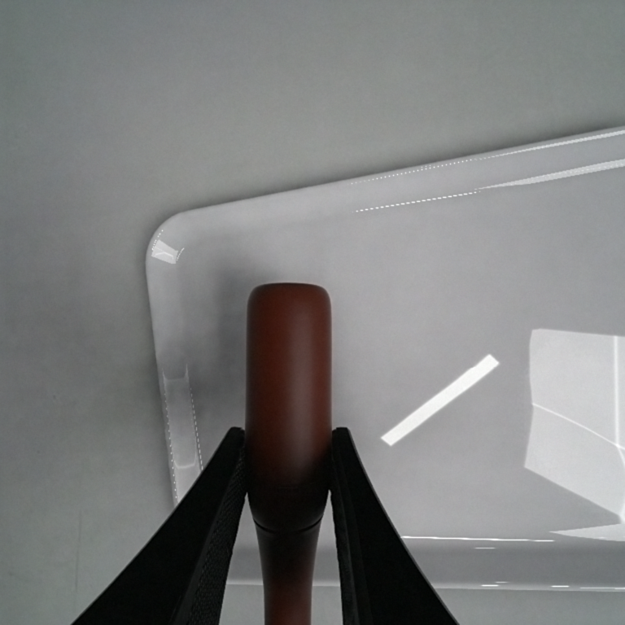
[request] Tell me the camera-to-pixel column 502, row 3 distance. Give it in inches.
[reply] 5.3
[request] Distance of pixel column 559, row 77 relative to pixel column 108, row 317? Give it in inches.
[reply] 10.3
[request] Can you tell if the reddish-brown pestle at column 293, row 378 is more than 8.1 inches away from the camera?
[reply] nope
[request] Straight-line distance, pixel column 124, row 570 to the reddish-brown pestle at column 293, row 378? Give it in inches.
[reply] 2.2
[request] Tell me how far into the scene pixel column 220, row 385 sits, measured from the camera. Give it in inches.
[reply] 6.0
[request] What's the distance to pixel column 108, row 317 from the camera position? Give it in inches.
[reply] 6.6
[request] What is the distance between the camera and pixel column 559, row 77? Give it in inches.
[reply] 5.2
